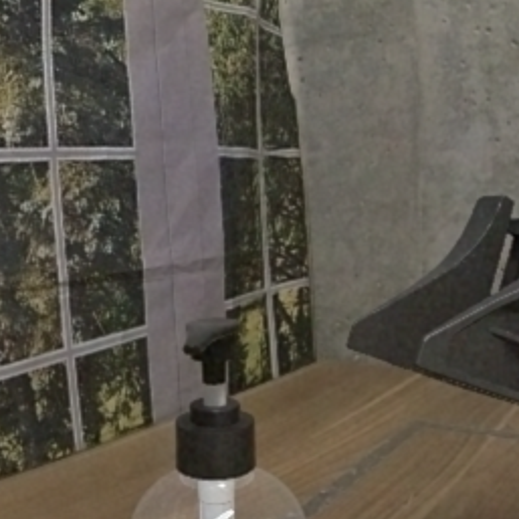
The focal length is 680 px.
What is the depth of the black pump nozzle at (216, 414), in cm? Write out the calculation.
Actual size ≈ 5.8 cm
Edge pixels: (216, 317), (216, 480)
Apparent size = 480 − 317 = 163 px
Depth = focal length × actual size / apparent size = 680 × 5.8 / 163 = 24.2 cm
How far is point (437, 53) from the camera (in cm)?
89.0
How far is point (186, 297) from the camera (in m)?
0.815
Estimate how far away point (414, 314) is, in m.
0.299
